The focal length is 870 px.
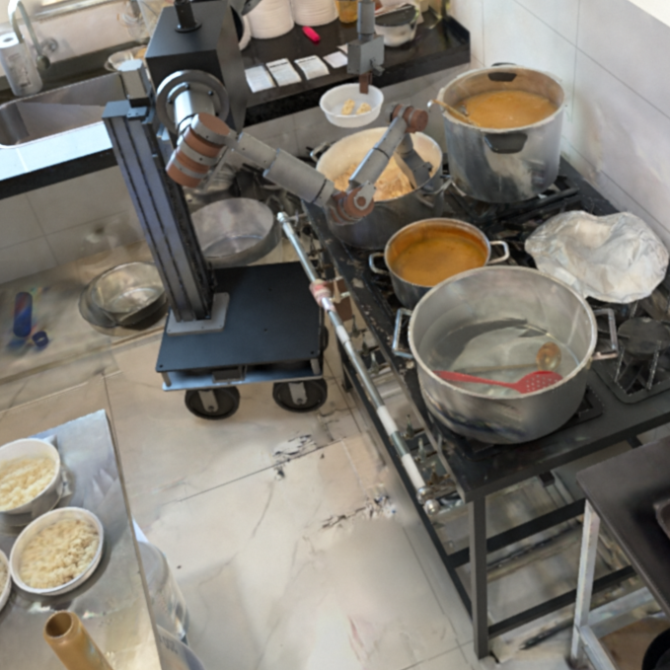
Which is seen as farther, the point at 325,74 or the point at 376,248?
the point at 325,74

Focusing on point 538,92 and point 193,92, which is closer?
point 193,92

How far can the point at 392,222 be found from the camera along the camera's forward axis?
88.72 inches

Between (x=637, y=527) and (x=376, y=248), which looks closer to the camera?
(x=637, y=527)

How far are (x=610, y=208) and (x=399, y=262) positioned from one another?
25.12 inches

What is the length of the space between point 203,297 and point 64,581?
121.2 cm

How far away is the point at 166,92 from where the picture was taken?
205.2 centimetres

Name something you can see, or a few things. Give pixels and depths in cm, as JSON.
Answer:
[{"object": "black gas stove", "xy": [650, 409], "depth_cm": 187.1}]

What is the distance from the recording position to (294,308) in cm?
288.1

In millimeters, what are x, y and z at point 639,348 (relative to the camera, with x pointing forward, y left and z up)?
(2001, -706, -31)

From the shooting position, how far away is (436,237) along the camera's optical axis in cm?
224.1

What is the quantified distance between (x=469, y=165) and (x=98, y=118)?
5.236ft

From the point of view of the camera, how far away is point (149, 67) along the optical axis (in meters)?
2.110

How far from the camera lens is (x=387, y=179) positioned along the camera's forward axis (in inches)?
94.94

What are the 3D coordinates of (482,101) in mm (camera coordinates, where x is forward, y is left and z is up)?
(2450, -424, 674)

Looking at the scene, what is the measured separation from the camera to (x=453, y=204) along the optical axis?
96.85 inches

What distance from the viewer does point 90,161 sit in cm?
281.4

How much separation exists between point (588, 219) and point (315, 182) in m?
0.782
